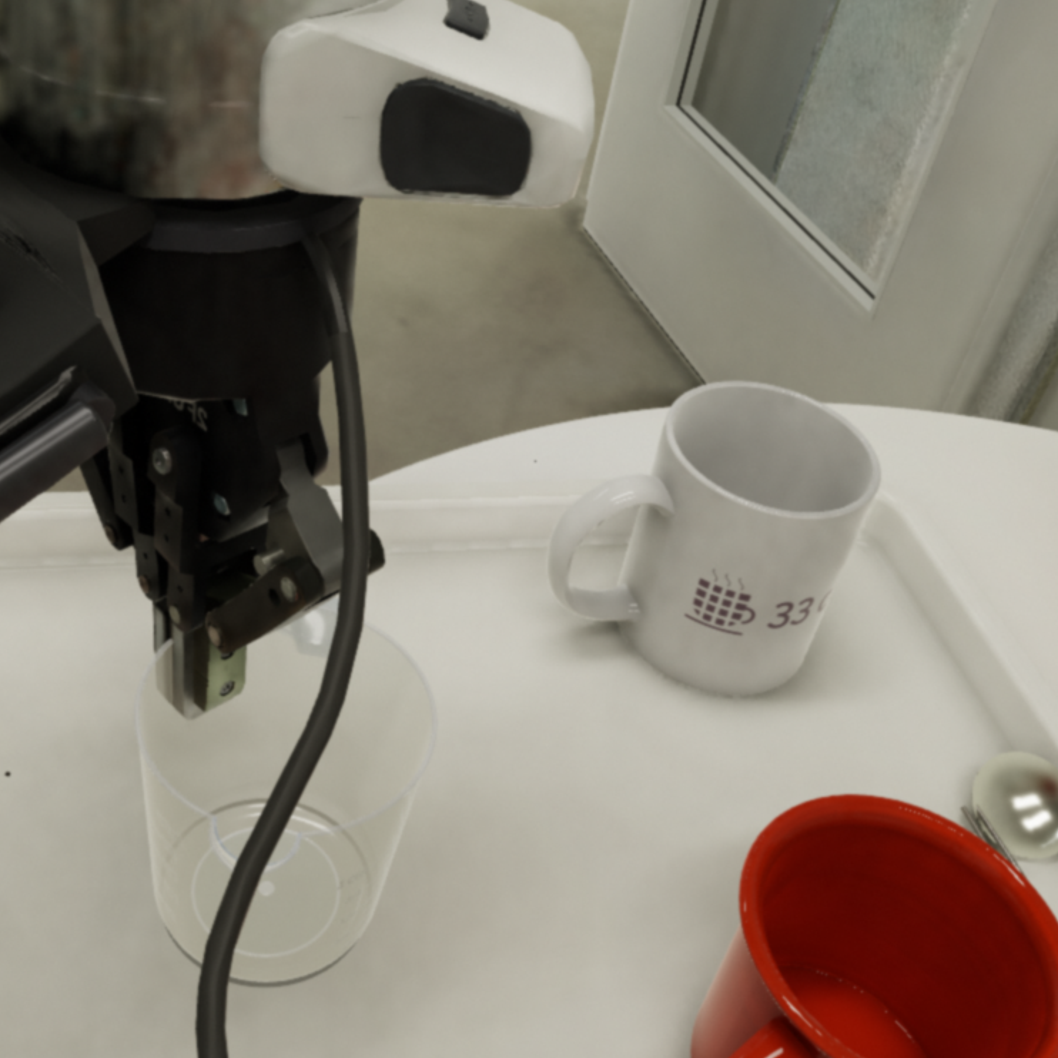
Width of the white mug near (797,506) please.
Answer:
9 cm
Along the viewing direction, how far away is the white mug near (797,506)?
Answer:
55 cm
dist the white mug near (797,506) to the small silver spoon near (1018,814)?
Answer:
14 cm
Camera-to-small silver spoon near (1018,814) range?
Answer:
49 cm
